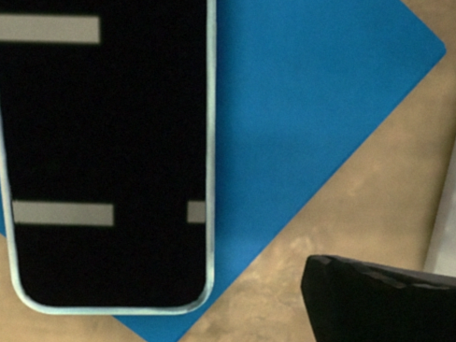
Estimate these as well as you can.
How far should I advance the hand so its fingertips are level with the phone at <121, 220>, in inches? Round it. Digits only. 1
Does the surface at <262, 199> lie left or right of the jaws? right
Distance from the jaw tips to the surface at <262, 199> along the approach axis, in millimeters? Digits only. 45
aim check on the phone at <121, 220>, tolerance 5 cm yes
